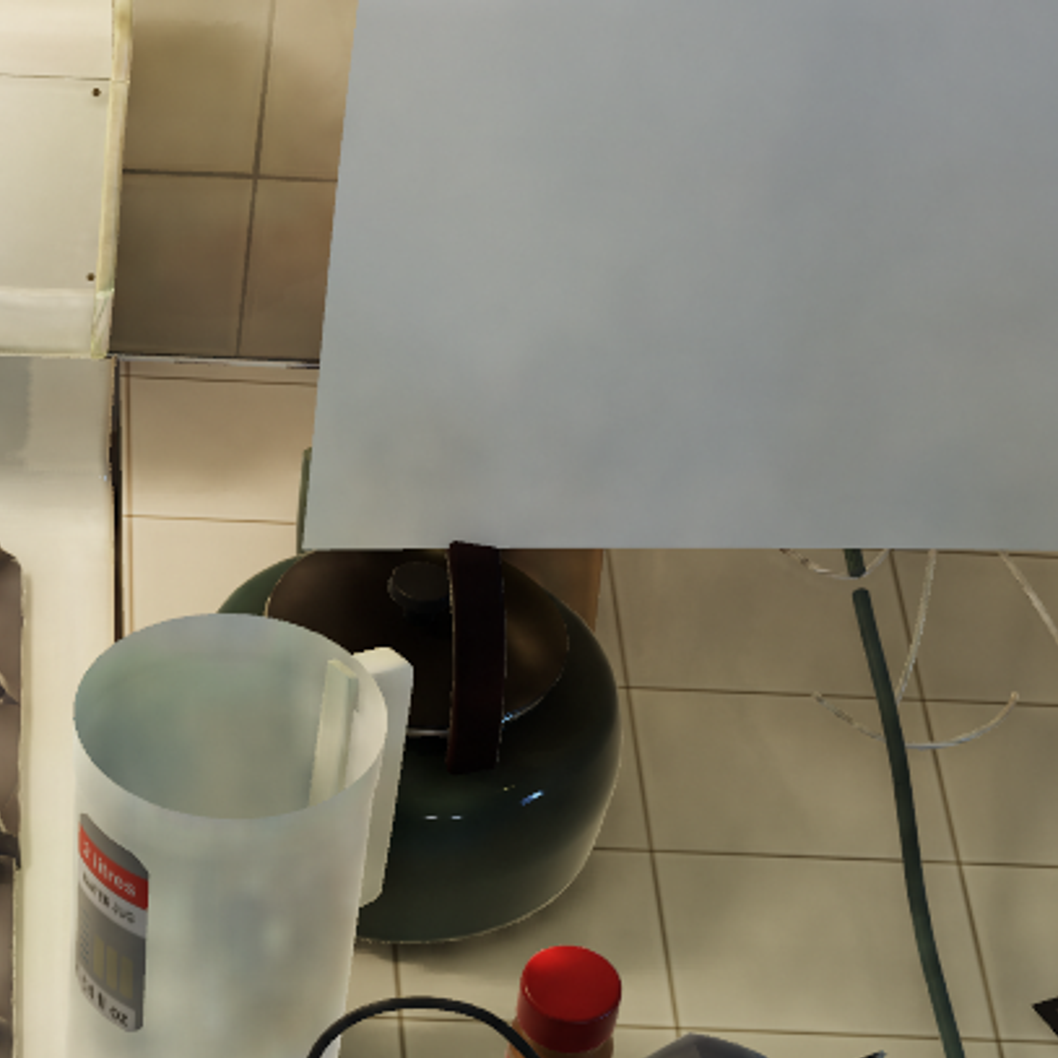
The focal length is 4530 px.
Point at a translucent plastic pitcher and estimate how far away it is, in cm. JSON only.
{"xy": [209, 999], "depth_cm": 182.3}
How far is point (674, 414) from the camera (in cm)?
190.0
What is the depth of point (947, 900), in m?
2.06
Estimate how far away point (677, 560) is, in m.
2.23
